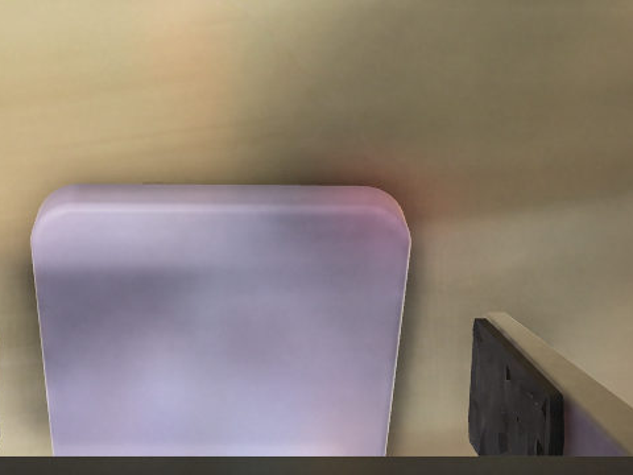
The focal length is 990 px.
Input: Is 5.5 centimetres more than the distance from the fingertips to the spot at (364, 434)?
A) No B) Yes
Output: B
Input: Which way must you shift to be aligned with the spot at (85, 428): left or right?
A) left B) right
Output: A
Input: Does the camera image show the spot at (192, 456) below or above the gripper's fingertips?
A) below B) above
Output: A
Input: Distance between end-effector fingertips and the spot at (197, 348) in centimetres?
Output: 1.2 centimetres
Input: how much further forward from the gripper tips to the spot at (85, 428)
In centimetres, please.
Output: 1.7 centimetres
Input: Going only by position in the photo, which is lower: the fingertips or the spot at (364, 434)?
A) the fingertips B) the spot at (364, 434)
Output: B
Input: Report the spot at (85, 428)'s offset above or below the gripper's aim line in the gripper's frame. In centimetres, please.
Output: down: 1.6 centimetres
